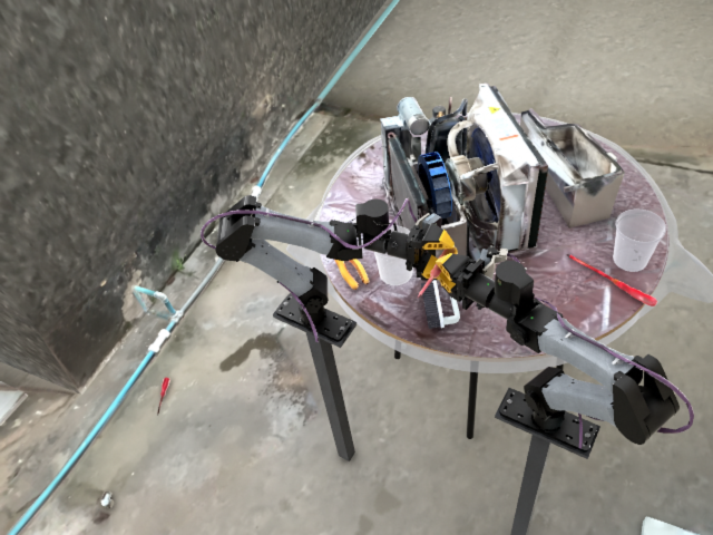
The scrub brush seen at (x=436, y=312) and the surface at (x=630, y=177): which one is nearer to the camera? -> scrub brush seen at (x=436, y=312)
Camera distance of the red screwdriver seen at (x=641, y=295), in m? Number only. -> 1.63
distance from camera to the surface at (x=455, y=215), in m? Number only. -> 1.73
How much distance separates the camera from the surface at (x=633, y=200), in m? Number only. -> 1.87
Tell me the distance from the camera to the open rectangular container seen at (x=584, y=196). Answer in m. Number only. -> 1.74
